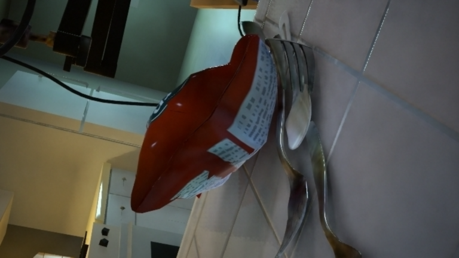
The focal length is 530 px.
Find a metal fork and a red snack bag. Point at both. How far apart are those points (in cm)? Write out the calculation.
Metal fork: pixel (302, 197), depth ≈ 29.1 cm
Red snack bag: pixel (177, 156), depth ≈ 34.2 cm
Gap in the image plane ≈ 7.7 cm
Depth gap = 34.2 - 29.1 = 5.1 cm
Straight-line distance = √(gap in the image plane² + depth gap²) = √(7.7² + 5.1²) = 9.2 cm
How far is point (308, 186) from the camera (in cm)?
29.6
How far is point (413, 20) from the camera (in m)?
0.232
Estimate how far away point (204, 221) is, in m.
0.502
